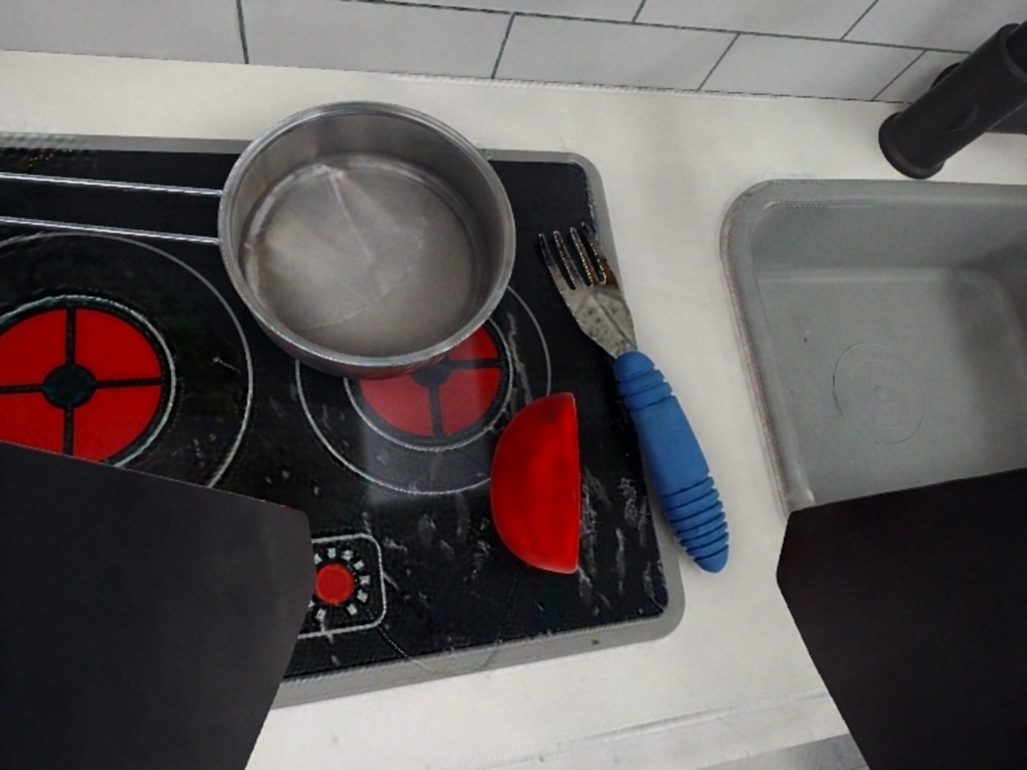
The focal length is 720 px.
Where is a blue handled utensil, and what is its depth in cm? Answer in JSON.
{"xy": [662, 429], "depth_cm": 25.8}
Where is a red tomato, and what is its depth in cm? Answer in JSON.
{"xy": [538, 476], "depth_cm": 20.8}
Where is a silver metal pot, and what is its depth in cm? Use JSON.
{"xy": [379, 213], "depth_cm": 26.9}
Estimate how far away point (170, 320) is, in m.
0.239
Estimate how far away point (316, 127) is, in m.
0.248
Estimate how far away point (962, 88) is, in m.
0.311
